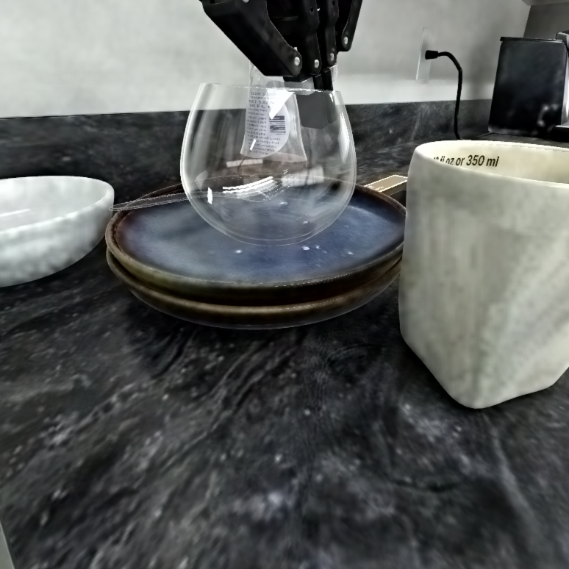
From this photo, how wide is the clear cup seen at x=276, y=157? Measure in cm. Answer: around 10.6 centimetres
